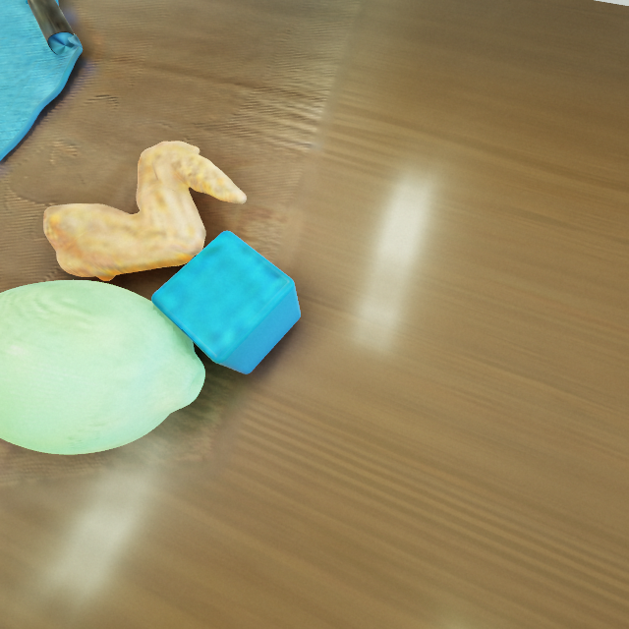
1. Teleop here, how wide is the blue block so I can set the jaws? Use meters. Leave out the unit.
0.038
